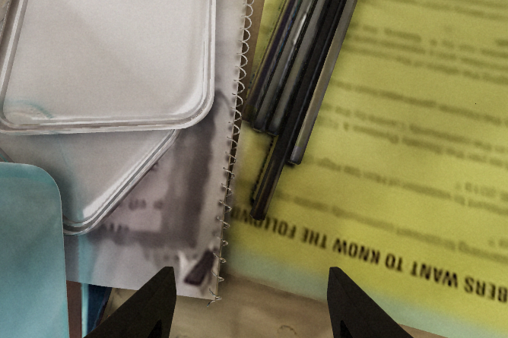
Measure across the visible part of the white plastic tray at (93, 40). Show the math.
True span ≈ 12.8 cm
Edge pixels: (6, 10), (215, 13)
Span in pixels = √((215 - 6)² + (13 - 10)²) = 209 px
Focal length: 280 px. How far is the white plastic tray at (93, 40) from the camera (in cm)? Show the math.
Distance from the camera = focal length × true span / span in pixels = 280 × 12.8 / 209 = 17.1 cm
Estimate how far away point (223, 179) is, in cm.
14.8
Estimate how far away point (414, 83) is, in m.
0.16
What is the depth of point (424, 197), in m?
0.14
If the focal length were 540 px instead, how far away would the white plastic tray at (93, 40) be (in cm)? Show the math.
Distance from the camera = focal length × true span / span in pixels = 540 × 12.8 / 209 = 33.1 cm
